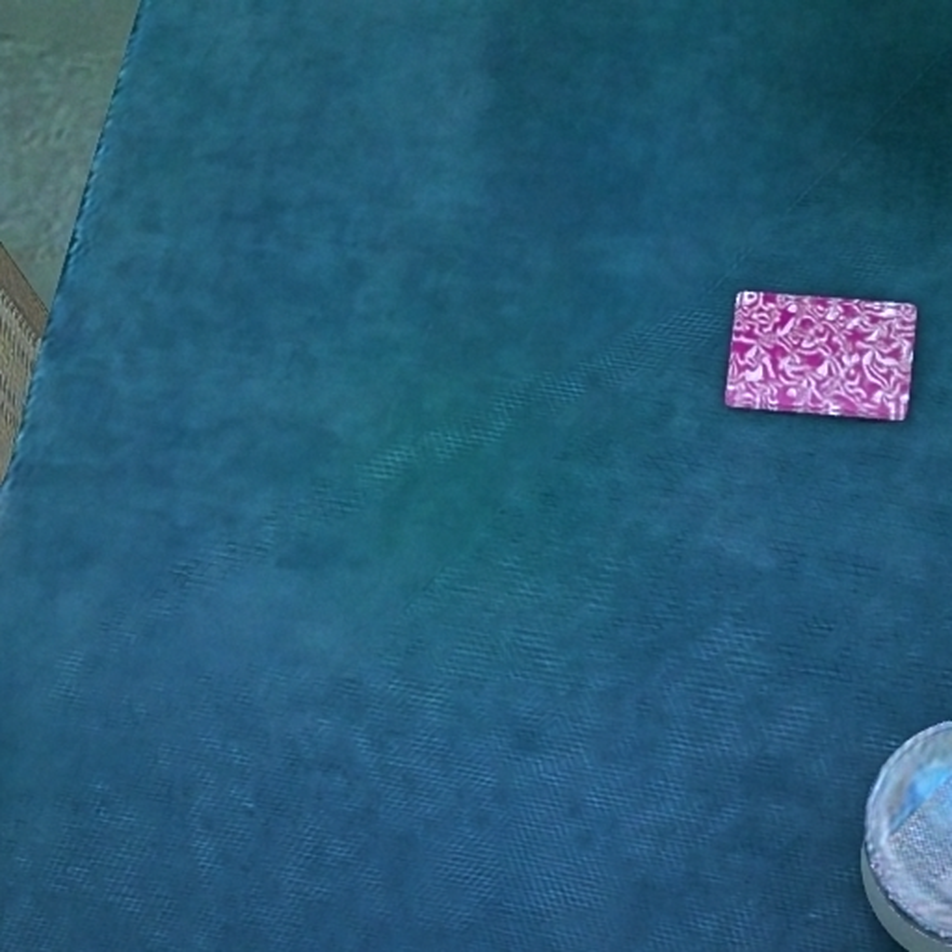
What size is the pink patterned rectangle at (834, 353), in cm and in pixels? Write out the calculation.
Physical size ≈ 8.7 cm
Edge pixels: (730, 345), (912, 359)
Size in the image = sqrt((912 - 730)^2 + (359 - 345)^2) = 183 px
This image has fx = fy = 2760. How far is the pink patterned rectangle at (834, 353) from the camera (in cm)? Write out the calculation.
Depth = focal length * physical size / size in the image = 2760 * 8.7 / 183 = 131.2 cm
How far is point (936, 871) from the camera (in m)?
1.18
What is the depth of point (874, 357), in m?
1.33
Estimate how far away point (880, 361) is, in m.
1.33
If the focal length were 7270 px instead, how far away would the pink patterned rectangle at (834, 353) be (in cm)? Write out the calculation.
Depth = focal length * physical size / size in the image = 7270 * 8.7 / 183 = 345.6 cm
